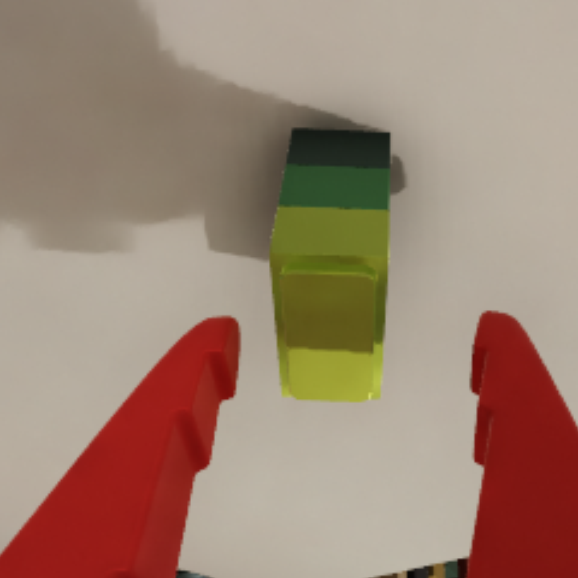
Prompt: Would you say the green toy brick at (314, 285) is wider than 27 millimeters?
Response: No.

